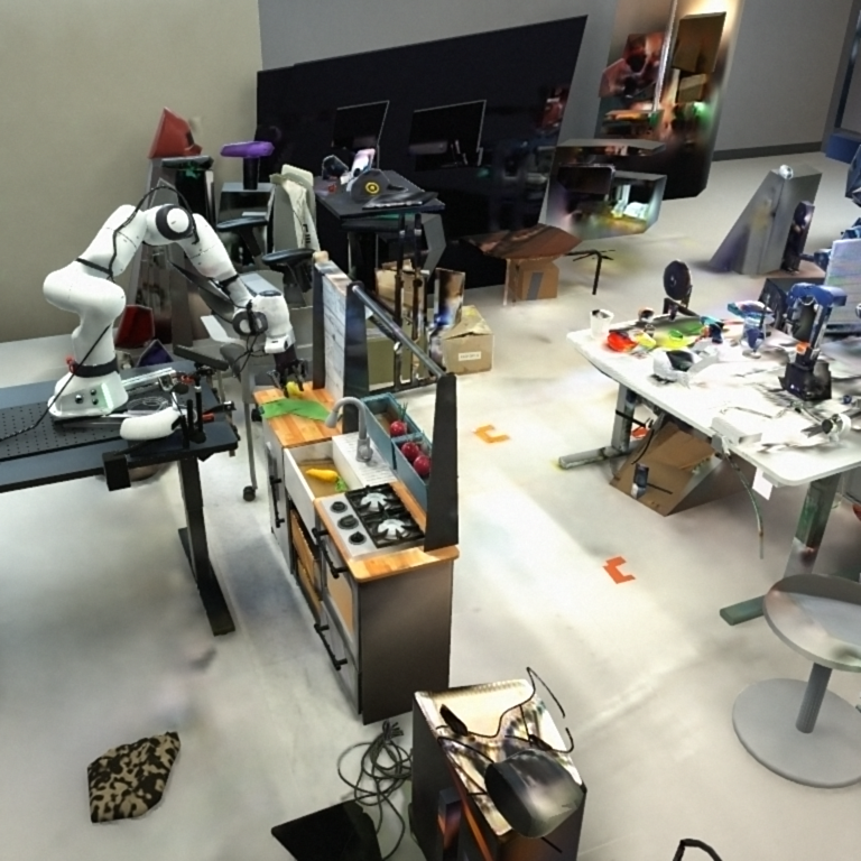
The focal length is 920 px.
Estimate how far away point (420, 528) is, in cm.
252.3
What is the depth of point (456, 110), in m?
4.331
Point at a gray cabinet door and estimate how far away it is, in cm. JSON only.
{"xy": [279, 506], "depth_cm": 316.4}
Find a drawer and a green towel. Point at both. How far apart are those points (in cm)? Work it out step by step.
Drawer: at (346, 669), depth ≈ 266.5 cm
Green towel: at (313, 409), depth ≈ 310.8 cm
Difference in the image plane ≈ 78.0 cm
Depth difference = 310.8 - 266.5 = 44.3 cm
Distance = √(difference in the image plane² + depth difference²) = √(78.0² + 44.3²) = 89.7 cm
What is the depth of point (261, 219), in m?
4.393
